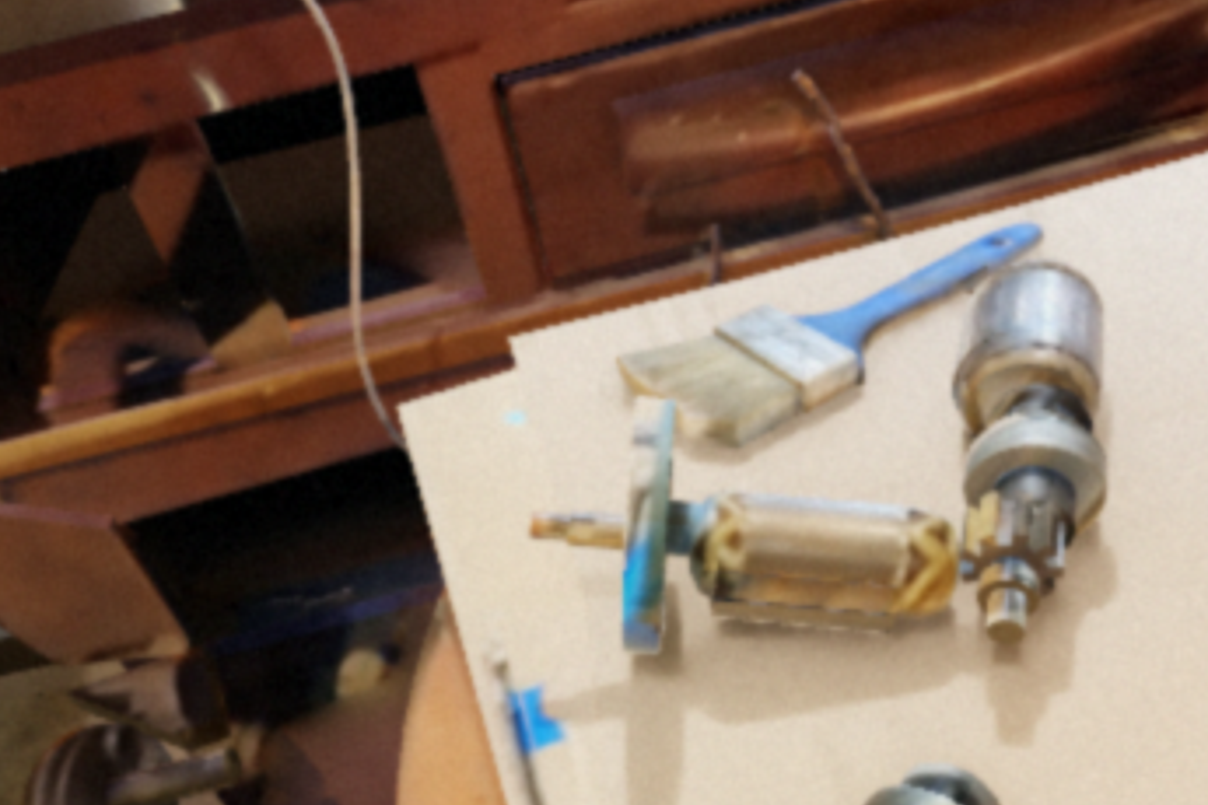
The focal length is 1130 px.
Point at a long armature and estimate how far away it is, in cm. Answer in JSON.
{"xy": [1010, 362], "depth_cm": 39.6}
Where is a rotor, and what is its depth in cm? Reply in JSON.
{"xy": [744, 558], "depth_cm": 35.1}
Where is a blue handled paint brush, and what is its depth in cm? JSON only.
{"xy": [754, 372], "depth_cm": 47.3}
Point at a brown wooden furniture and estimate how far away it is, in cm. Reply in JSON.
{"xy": [1073, 19], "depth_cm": 64.9}
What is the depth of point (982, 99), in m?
0.671
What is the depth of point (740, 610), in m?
0.360
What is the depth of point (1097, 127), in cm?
70.3
